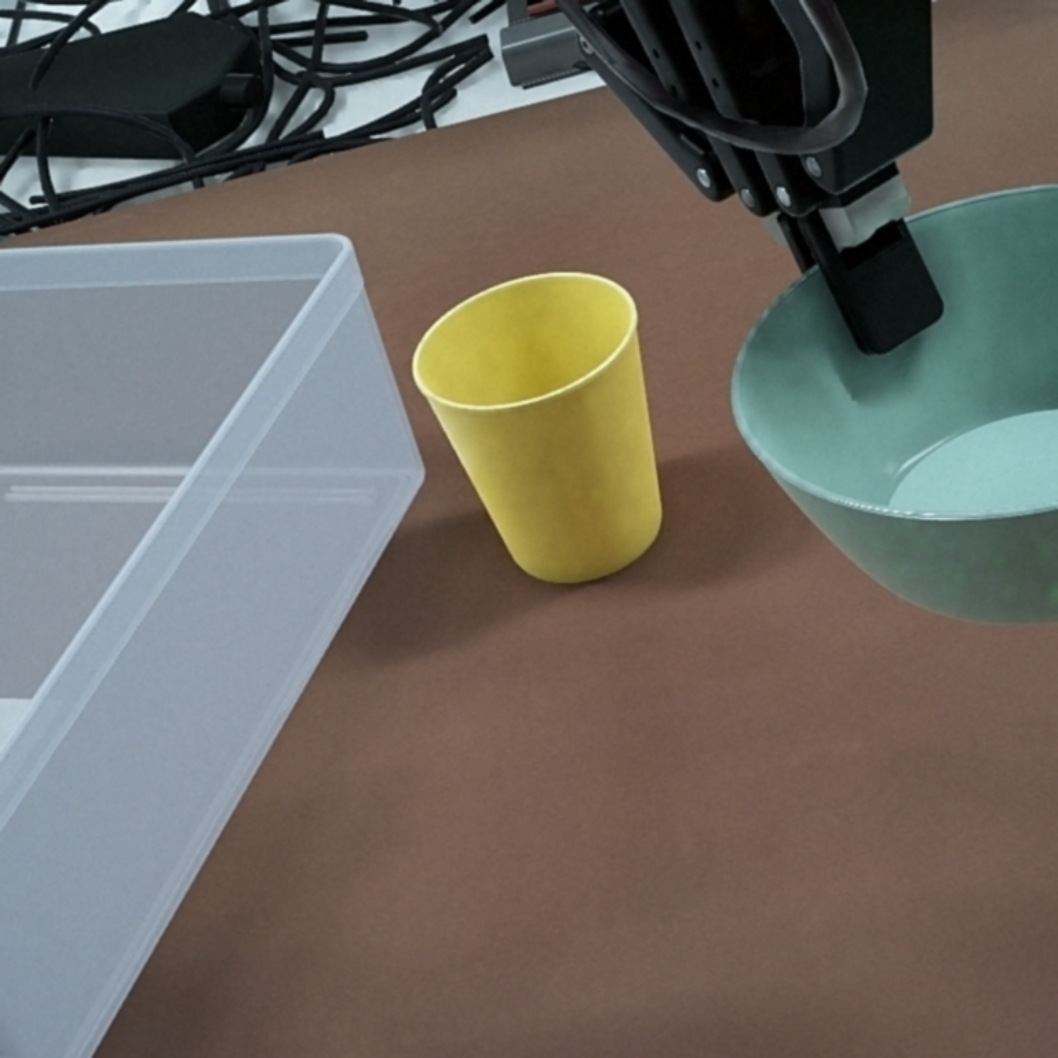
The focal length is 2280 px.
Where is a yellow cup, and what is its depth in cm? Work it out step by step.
Position in the image: (561, 338)
Edges: (517, 279), (555, 582)
Size in pixels = √((555 - 517)² + (582 - 279)²) = 305 px
Actual size ≈ 10.6 cm
Distance = focal length · actual size / size in pixels = 2280 · 10.6 / 305 = 79.2 cm
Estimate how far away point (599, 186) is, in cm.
100.5
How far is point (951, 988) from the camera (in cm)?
61.3
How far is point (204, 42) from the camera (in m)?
1.187
